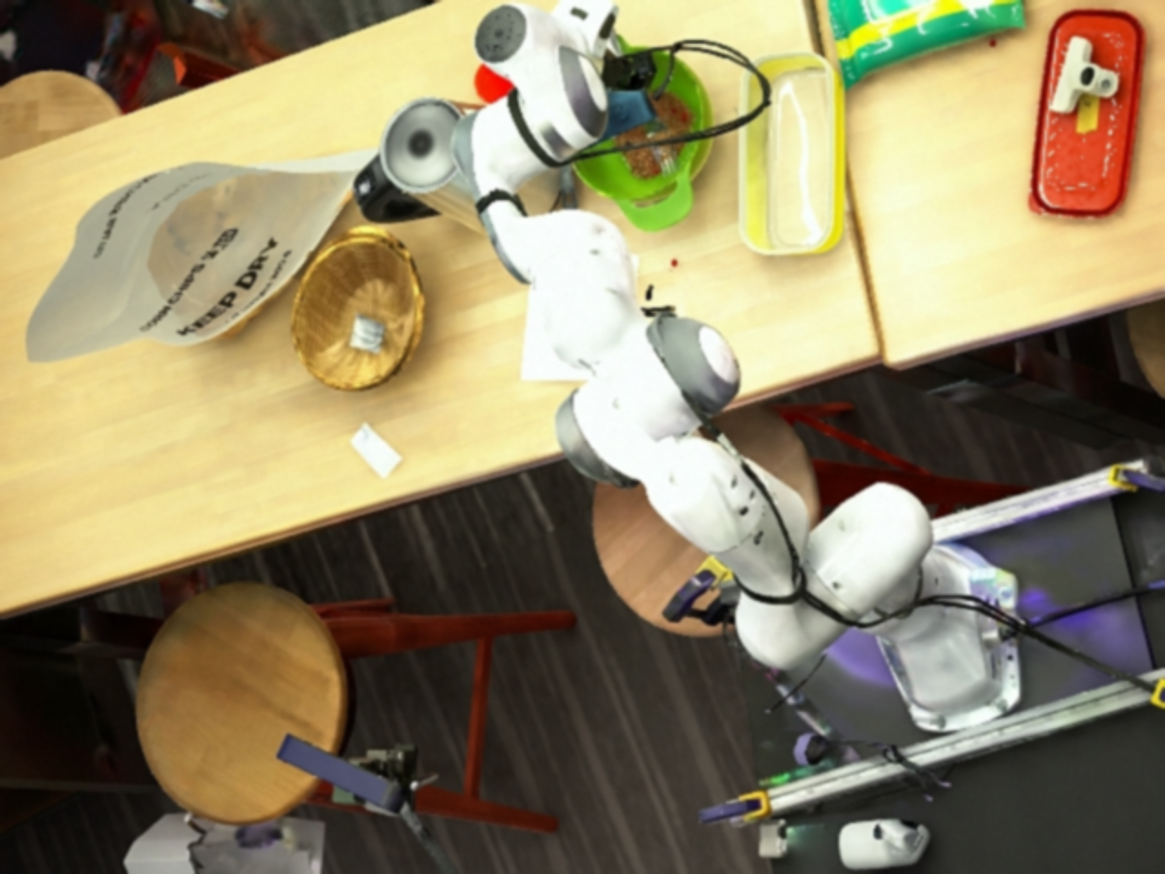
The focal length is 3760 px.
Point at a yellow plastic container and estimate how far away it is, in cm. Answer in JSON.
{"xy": [785, 161], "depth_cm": 446.3}
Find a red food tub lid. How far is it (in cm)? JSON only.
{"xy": [1071, 177], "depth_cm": 428.7}
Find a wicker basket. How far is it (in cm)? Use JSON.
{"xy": [372, 272], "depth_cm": 466.0}
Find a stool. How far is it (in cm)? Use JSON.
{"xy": [193, 700], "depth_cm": 511.3}
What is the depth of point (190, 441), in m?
4.800
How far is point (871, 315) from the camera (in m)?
4.396
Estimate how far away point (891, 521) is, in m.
4.123
